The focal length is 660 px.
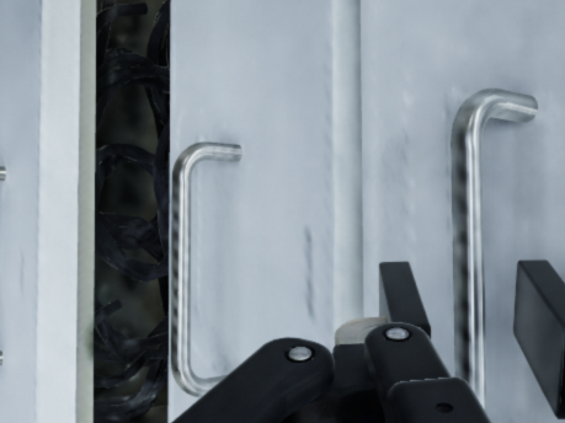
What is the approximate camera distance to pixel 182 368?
0.275 meters

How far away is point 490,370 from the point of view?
0.641 ft

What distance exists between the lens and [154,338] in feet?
1.320

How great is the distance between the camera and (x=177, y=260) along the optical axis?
27.6 centimetres

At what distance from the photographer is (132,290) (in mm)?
465

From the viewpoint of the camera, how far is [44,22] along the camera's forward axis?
326mm

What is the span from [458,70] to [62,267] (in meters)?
0.213

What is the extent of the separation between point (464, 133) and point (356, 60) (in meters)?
0.092

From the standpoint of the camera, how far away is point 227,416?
0.332 feet

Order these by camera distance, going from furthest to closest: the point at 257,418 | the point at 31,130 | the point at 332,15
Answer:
the point at 31,130
the point at 332,15
the point at 257,418

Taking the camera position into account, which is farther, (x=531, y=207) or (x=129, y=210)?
(x=129, y=210)

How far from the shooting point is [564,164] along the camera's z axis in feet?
0.579

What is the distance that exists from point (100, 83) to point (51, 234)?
0.116m

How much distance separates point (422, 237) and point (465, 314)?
0.183 ft

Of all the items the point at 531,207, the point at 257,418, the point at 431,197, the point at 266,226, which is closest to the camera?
the point at 257,418

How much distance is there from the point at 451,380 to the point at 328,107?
0.160 metres

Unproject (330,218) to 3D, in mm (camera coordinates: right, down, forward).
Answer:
(18, 2, 242)

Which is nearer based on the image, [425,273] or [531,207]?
[531,207]

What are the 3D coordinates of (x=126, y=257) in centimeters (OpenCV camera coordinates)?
(-9.4, 2.8, 40.7)

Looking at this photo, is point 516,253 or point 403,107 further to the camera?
point 403,107

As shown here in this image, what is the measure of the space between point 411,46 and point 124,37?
29.5 centimetres

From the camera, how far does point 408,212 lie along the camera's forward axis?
0.736ft

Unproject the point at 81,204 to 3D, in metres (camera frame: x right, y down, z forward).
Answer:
(-0.102, -0.004, 0.345)
